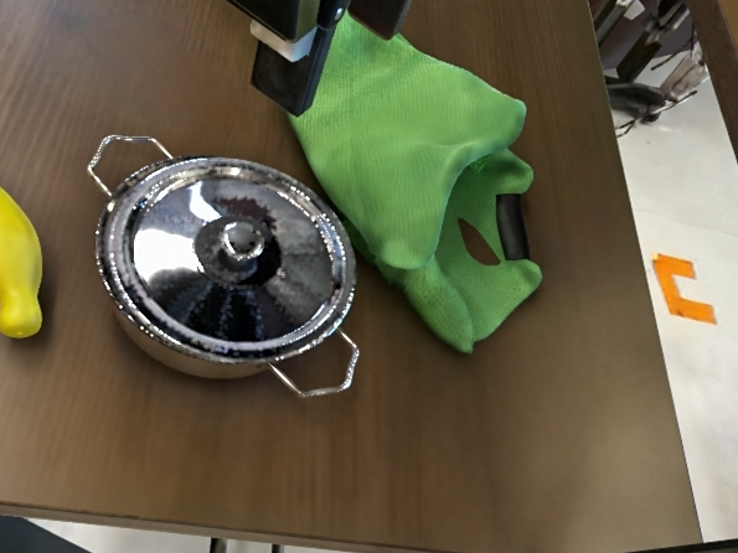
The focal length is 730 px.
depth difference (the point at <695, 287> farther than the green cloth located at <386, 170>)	118.9 cm
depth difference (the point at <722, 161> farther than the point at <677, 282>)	29.7 cm
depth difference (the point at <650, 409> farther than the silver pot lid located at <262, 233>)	6.9 cm
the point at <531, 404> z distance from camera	34.7 cm
